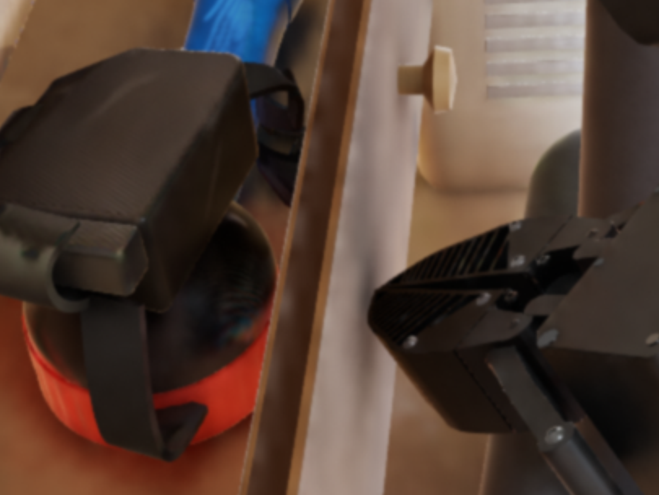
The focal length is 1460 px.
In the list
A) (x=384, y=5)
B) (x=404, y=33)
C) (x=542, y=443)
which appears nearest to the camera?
(x=542, y=443)

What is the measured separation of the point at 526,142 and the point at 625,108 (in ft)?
2.192

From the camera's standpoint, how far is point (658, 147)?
55.1cm

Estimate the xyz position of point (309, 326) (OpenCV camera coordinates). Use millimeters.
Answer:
(-5, 20, 379)

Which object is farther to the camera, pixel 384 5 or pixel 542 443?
pixel 384 5

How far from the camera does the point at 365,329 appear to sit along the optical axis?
1.303ft

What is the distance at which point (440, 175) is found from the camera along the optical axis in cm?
124.3

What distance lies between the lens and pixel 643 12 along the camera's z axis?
22.7 centimetres

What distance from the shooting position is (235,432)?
0.448 meters

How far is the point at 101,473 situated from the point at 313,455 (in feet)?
0.485

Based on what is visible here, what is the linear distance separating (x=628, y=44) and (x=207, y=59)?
17.6 centimetres

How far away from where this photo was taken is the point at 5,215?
1.255ft

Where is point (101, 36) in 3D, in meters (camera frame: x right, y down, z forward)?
(-0.091, -0.084, 0.586)

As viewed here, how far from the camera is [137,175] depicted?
390mm

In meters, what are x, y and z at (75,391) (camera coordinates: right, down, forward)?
(-0.074, 0.042, 0.431)

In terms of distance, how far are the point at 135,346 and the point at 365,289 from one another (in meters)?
0.063

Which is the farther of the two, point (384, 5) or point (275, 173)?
point (275, 173)

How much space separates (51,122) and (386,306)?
0.110 m

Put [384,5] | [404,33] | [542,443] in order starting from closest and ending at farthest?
1. [542,443]
2. [384,5]
3. [404,33]

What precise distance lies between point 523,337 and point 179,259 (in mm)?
111

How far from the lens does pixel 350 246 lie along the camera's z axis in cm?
36.4

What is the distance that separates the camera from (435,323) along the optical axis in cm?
36.6
